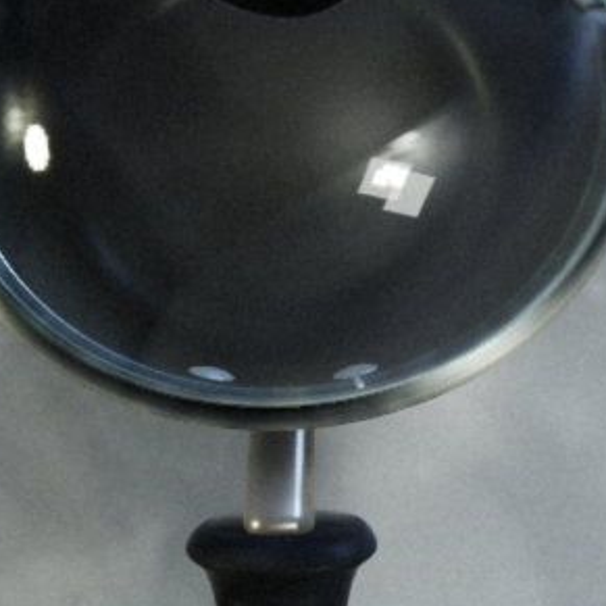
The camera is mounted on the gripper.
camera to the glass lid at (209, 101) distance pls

7.7 centimeters.

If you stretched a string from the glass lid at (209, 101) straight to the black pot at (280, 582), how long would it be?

8.2 centimeters.

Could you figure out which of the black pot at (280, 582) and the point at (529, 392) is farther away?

The point at (529, 392).

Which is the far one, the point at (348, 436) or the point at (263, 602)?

The point at (348, 436).

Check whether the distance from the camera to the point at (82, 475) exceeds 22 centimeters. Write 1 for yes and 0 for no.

0

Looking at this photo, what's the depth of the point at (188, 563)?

17.3 centimeters.

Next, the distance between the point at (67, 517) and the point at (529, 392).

17.6 centimeters.

